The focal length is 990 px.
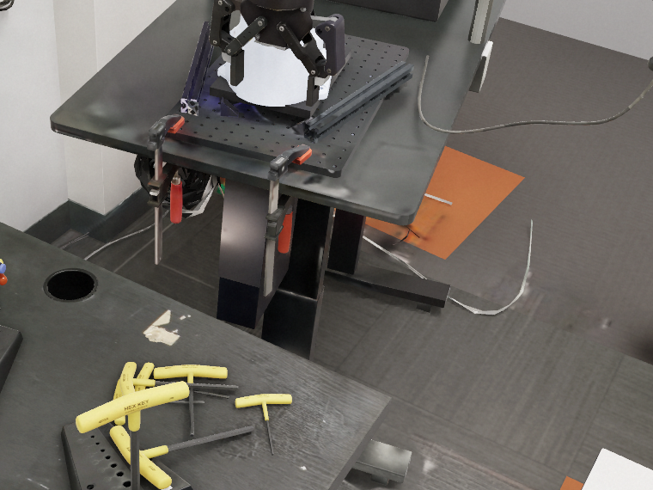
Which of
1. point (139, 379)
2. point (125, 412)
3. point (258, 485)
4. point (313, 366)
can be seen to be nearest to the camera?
point (125, 412)

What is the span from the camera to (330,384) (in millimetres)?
1414

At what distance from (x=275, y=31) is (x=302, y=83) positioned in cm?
51.1

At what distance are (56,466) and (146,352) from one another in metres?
0.237

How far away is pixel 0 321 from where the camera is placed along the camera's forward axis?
56.88 inches

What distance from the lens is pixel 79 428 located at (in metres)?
1.048

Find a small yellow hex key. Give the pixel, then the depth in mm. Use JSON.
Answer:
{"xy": [275, 399], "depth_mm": 1365}

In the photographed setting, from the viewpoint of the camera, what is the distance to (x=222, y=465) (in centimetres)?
127.6

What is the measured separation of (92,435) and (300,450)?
0.898 feet

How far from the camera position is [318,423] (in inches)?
53.24

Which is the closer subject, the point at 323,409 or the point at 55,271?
the point at 323,409

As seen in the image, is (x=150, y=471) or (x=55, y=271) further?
(x=55, y=271)

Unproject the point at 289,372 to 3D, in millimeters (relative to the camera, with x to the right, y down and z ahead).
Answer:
(-53, 185, 1425)

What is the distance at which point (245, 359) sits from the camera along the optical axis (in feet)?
4.711

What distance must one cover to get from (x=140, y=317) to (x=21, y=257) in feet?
0.789

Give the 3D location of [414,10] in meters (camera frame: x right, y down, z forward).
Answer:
(0.173, -0.462, 1.971)

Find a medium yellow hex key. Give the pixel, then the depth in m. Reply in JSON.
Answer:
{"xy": [128, 388], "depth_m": 1.310}

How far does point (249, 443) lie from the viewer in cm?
131.1

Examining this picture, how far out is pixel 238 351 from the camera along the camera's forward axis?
144.9 centimetres
